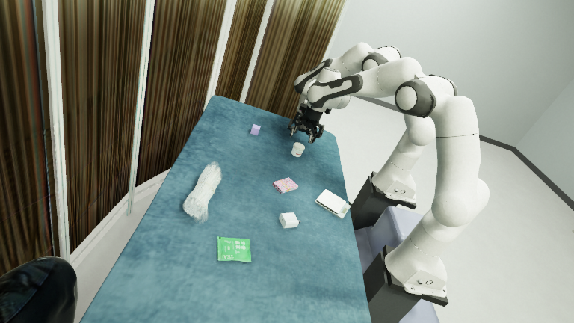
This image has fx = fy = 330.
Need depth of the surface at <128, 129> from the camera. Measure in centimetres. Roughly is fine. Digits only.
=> 148
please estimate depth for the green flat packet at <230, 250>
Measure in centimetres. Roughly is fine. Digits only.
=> 97
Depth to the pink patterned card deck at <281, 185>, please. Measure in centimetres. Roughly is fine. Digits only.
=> 128
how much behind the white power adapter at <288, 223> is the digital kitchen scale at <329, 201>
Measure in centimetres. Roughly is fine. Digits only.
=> 19
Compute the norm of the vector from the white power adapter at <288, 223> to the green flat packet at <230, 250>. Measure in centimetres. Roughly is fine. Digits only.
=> 23
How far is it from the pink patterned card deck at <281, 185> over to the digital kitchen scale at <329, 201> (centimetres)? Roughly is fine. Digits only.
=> 21
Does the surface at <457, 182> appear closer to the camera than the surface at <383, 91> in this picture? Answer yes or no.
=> Yes
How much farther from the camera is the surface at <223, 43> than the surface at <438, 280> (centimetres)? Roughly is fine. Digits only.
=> 70
